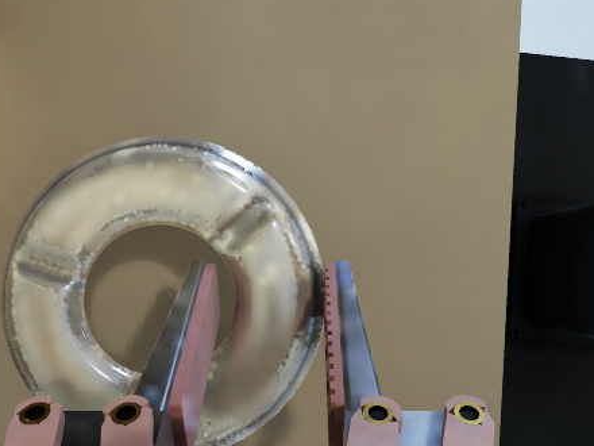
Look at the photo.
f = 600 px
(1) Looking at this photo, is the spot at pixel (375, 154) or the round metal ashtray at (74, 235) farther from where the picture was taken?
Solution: spot at pixel (375, 154)
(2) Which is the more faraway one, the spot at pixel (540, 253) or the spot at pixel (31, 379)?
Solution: spot at pixel (540, 253)
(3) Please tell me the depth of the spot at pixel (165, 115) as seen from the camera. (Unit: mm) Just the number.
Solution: 292
